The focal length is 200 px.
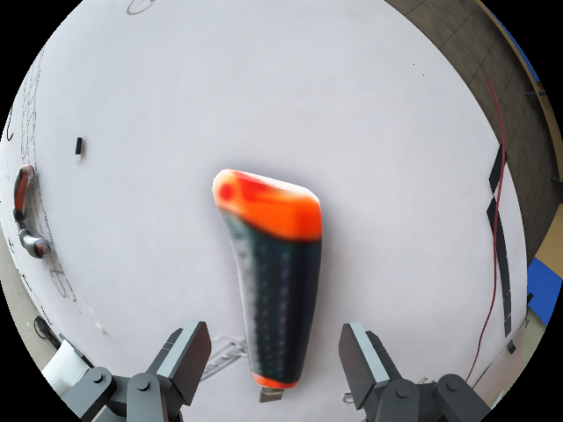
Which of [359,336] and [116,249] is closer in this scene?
[359,336]

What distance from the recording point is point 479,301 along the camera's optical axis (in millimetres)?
114

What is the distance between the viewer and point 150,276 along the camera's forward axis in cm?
10.6

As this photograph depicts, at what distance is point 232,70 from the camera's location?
8.7 cm

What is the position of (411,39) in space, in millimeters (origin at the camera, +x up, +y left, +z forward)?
(119, -90, 80)

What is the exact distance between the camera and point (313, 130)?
0.306ft

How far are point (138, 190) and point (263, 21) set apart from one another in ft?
0.413

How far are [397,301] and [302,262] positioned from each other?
8.6 cm

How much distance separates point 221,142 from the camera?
94 millimetres

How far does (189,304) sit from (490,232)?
0.795 ft

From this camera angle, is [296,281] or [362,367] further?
[296,281]

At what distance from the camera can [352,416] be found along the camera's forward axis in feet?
0.446

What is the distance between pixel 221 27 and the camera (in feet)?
0.263

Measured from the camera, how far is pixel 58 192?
0.317 feet

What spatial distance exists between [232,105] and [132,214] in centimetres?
8.8

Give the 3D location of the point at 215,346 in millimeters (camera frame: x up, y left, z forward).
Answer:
(-98, 48, 115)

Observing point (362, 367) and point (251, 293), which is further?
point (251, 293)
